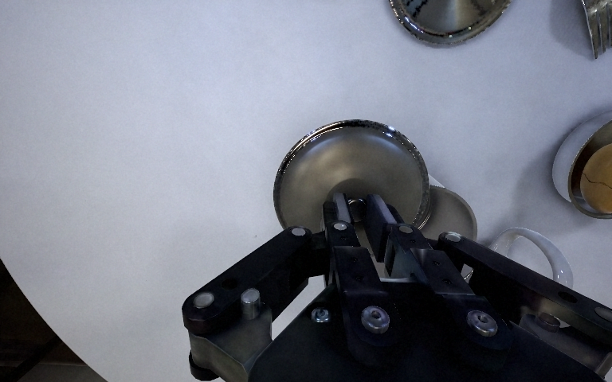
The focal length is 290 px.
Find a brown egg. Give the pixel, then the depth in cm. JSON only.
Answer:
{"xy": [603, 193], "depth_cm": 24.4}

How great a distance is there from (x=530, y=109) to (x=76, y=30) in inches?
14.64

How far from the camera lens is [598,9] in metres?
0.211

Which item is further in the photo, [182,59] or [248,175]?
[248,175]

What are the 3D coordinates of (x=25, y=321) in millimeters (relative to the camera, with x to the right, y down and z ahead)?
(-1233, 576, 1289)

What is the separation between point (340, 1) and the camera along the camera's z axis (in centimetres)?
21.9

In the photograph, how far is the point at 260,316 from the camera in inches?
3.42

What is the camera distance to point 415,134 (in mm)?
259

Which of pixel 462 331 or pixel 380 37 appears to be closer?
pixel 462 331

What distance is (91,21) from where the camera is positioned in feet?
0.728

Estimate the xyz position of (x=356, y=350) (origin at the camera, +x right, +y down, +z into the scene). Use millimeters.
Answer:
(12, 37, 68)

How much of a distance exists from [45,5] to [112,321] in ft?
1.024

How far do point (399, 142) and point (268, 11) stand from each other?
0.479 feet

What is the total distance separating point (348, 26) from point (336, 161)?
128 millimetres

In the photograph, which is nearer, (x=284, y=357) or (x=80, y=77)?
(x=284, y=357)

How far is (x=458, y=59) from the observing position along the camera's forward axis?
9.27 inches

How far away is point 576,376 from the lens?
0.225 feet

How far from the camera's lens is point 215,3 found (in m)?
0.219

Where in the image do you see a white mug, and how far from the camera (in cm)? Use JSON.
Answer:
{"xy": [563, 266], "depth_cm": 22.3}
